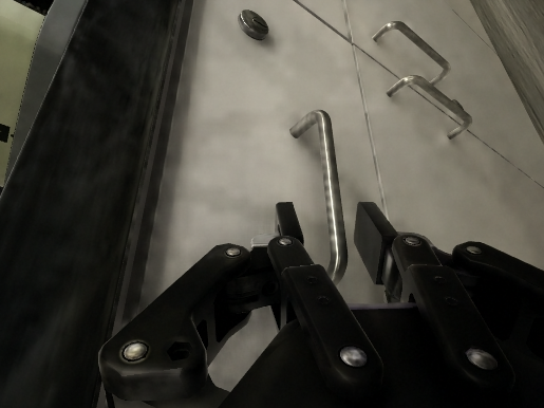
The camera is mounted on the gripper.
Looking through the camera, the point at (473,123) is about 491 mm away.
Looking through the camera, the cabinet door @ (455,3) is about 817 mm away.
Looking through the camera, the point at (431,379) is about 78 mm away.
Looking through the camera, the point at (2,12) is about 256 mm away.
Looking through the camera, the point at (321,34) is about 319 mm away.
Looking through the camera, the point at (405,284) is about 112 mm away.
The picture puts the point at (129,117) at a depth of 147 mm.
